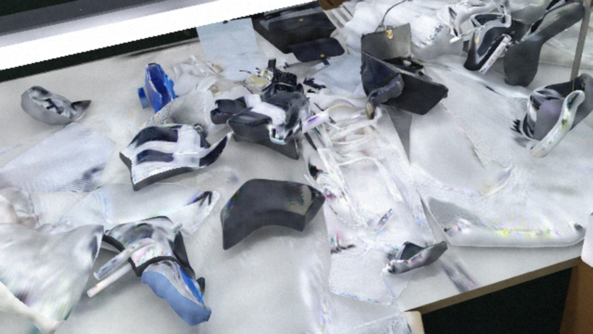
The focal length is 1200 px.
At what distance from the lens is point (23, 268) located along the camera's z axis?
325.1cm

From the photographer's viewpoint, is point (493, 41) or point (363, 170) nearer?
point (363, 170)

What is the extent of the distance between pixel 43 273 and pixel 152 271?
0.298 metres

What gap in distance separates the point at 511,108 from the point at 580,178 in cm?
40.5

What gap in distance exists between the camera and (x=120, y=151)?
386.4 cm

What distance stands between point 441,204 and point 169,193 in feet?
2.809

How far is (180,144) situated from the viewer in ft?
12.765

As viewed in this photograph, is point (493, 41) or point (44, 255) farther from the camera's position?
point (493, 41)

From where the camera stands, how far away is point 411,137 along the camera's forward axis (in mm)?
3962

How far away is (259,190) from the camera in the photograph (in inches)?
140.37

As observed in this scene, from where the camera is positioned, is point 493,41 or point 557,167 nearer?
point 557,167

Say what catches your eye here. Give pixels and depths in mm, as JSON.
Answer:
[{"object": "pale blue sheet", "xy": [214, 36], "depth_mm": 4419}, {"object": "wrapped black bag", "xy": [283, 118], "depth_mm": 3833}, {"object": "dark leather-like pouch", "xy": [409, 93], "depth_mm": 3980}]

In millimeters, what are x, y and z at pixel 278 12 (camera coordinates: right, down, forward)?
(-67, -574, 4480)

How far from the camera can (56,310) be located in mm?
3210

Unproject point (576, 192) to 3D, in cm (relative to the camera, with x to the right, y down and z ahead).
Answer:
(87.2, 7.9, 374.3)

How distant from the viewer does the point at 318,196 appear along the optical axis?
3598 millimetres

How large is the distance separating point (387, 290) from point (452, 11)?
1196 mm

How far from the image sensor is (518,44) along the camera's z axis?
158.38 inches
